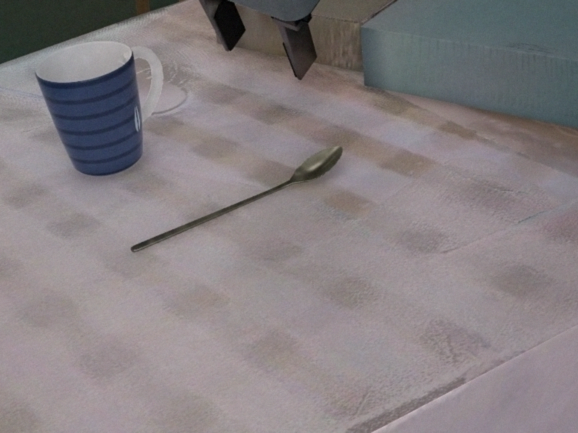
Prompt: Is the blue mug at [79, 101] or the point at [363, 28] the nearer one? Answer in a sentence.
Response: In the comparison between the blue mug at [79, 101] and the point at [363, 28], the closer to the camera is the blue mug at [79, 101].

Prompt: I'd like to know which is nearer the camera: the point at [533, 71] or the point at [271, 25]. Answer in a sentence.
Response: The point at [533, 71] and the point at [271, 25] differ in depth, and the closer of them is the point at [533, 71].

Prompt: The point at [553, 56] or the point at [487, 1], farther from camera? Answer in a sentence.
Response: Of the point at [553, 56] and the point at [487, 1], the one farther from the camera is the point at [487, 1].

